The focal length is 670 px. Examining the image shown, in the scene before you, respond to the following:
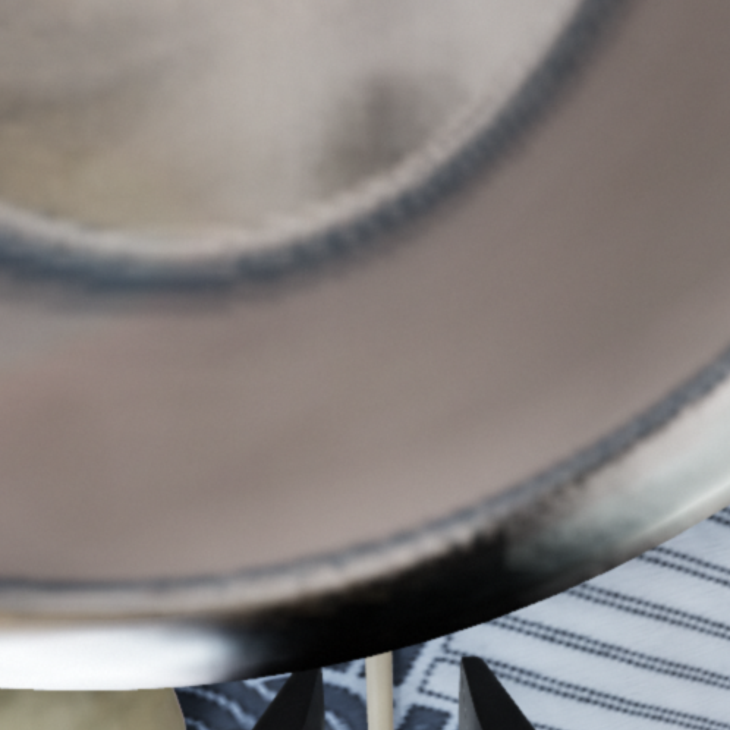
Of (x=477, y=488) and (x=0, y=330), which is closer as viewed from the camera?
(x=477, y=488)

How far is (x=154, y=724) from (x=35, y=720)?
0.059ft

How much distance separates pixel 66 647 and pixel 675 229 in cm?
6.8

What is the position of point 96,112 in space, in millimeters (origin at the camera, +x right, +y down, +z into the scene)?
(-33, -31, 86)

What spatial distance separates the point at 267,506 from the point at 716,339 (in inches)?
1.68

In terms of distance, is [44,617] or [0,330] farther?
[0,330]

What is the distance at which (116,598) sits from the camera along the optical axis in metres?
0.060

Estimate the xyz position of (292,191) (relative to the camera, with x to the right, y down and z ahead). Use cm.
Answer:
(-0.9, -2.2, 8.8)

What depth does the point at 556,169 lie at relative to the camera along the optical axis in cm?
7.9

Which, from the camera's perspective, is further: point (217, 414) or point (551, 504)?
point (217, 414)

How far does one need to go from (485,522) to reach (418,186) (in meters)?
0.048

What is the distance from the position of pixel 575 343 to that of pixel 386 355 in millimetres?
23

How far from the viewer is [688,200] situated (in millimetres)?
63

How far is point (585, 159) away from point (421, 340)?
0.028 m

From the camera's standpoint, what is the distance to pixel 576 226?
7.3cm

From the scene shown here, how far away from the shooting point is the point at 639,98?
0.243 feet

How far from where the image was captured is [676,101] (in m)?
0.070

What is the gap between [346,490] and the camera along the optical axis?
0.064 meters

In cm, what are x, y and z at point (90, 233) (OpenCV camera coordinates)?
(-3.6, -1.7, 9.1)

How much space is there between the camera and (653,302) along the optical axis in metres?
0.060

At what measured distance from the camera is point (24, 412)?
78mm
